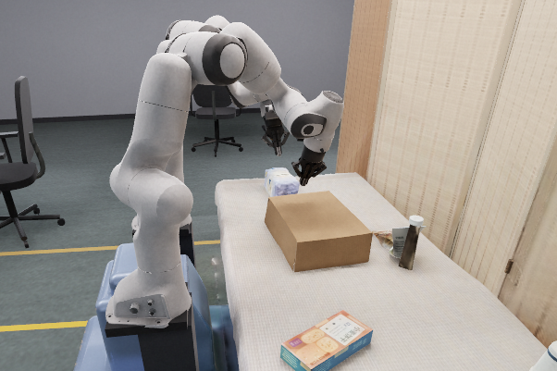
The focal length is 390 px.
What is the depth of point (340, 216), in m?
1.329
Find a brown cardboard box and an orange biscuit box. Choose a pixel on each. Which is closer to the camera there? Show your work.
Brown cardboard box: pixel (319, 238), depth ≈ 119.6 cm
Orange biscuit box: pixel (346, 340), depth ≈ 89.7 cm
Comparison: 89.7 < 119.6
Closer: orange biscuit box
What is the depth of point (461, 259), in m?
1.486
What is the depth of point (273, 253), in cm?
131.9
